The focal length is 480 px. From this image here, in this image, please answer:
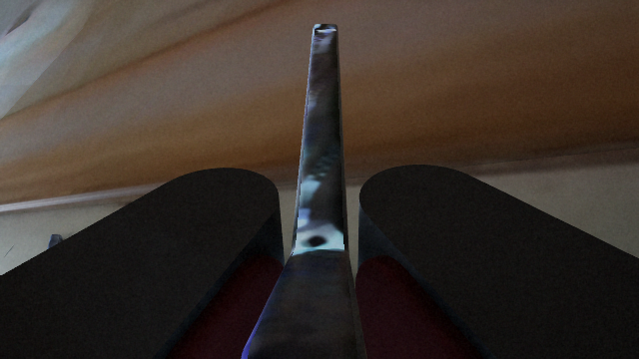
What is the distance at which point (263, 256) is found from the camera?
2.45 inches

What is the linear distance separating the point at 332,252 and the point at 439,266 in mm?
17

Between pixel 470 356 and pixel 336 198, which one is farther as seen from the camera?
pixel 336 198

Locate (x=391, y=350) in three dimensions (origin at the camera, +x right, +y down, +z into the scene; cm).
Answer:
(0.9, 2.2, 6.1)

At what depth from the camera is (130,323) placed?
50mm

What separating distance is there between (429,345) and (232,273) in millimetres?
24

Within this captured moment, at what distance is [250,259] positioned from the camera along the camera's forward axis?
0.198 feet

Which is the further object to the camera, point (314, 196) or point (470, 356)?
point (314, 196)

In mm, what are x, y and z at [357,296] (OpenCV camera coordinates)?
(5, 17, 68)

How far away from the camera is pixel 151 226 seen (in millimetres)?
64

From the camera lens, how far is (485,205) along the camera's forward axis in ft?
0.215

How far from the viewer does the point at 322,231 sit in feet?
0.249

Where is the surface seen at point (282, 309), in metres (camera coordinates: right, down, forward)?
(-0.003, 0.011, 0.041)

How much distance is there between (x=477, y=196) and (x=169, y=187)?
4.5 cm

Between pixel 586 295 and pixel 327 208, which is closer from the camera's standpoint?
pixel 586 295

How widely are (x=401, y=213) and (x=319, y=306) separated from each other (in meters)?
0.026

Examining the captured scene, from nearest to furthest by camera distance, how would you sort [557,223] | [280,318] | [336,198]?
[280,318] < [557,223] < [336,198]

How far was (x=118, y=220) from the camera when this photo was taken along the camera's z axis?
65 mm

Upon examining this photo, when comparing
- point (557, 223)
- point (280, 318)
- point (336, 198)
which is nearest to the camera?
point (280, 318)

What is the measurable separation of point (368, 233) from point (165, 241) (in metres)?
0.027

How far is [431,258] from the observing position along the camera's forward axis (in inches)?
2.24

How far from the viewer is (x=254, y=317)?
60 mm
